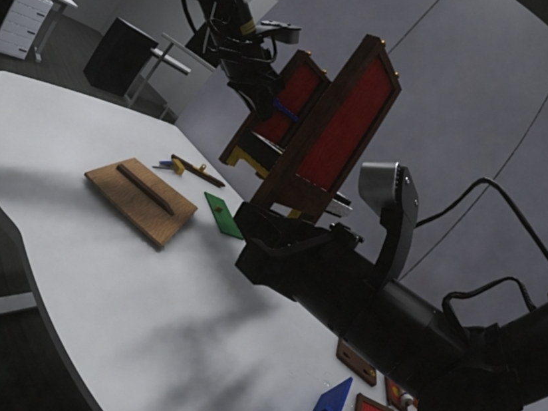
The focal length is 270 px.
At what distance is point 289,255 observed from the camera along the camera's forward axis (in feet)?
0.51

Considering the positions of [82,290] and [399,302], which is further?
[82,290]

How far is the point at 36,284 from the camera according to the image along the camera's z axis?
168 millimetres

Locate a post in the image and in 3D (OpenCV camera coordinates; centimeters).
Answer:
(200, 171), at (-17.8, -8.2, 63.9)

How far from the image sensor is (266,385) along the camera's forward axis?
0.883ft

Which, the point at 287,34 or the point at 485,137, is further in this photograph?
the point at 485,137

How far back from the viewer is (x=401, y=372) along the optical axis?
125 millimetres

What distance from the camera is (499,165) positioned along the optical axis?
48.2 cm

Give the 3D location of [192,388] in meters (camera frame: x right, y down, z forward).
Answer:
(-0.077, 0.172, 0.207)

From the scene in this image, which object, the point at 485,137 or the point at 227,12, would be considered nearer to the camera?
the point at 227,12

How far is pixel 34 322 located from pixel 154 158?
76.6 cm

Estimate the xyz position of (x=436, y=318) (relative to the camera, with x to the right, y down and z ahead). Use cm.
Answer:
(9.8, 6.7, 13.3)

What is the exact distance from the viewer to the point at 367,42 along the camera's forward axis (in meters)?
0.21

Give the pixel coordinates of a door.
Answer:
(394, 388)

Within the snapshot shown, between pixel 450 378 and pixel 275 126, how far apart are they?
42.5 centimetres

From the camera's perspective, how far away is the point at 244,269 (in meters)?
0.15

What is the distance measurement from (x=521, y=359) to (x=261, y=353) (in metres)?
0.29

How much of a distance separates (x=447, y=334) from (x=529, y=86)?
75.3 centimetres

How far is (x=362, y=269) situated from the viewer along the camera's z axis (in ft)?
0.55

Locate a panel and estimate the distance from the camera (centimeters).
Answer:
(136, 203), 35.5 centimeters
